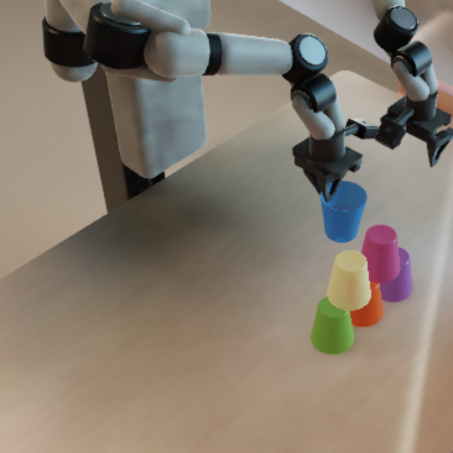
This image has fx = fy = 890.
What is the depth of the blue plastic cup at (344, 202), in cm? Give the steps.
Physical span ≈ 10.4 cm
Edges: (344, 180), (344, 242)
Span in the image = 242 - 180 = 62 px
Distance = focal length * physical span / span in the image = 890 * 10.4 / 62 = 149.3 cm
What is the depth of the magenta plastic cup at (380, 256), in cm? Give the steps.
Physical span ≈ 10.7 cm
Edges: (377, 224), (383, 283)
Span in the image = sqrt((383 - 377)^2 + (283 - 224)^2) = 59 px
Distance = focal length * physical span / span in the image = 890 * 10.7 / 59 = 161.4 cm
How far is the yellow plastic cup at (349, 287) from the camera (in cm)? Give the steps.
Physical span ≈ 10.6 cm
Edges: (349, 250), (349, 310)
Span in the image = 310 - 250 = 60 px
Distance = focal length * physical span / span in the image = 890 * 10.6 / 60 = 157.2 cm
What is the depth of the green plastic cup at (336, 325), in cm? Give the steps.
Physical span ≈ 6.7 cm
Edges: (313, 325), (351, 325)
Span in the image = 351 - 313 = 38 px
Distance = focal length * physical span / span in the image = 890 * 6.7 / 38 = 156.9 cm
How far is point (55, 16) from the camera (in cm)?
143.3
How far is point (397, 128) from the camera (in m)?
1.55
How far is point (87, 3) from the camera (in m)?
1.24
